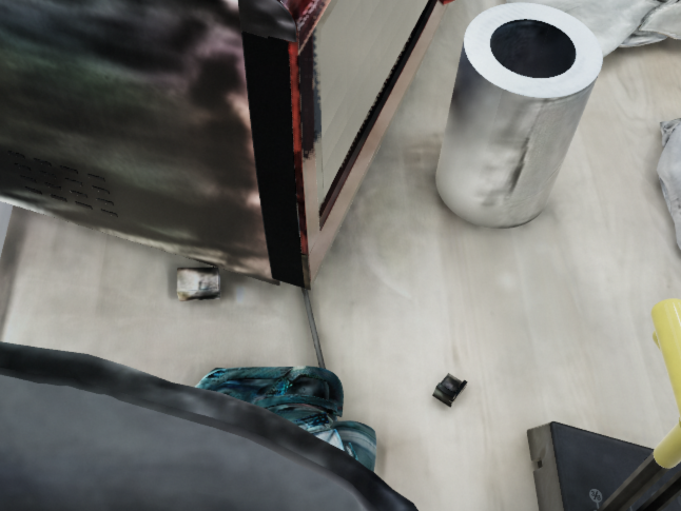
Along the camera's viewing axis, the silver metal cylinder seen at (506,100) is 0.556 m out.
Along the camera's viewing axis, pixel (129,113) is 0.494 m out.
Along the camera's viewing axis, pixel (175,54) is 0.436 m out.
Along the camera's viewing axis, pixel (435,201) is 0.687 m out.
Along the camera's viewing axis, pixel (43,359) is 0.258 m out.
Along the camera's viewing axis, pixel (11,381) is 0.267 m out.
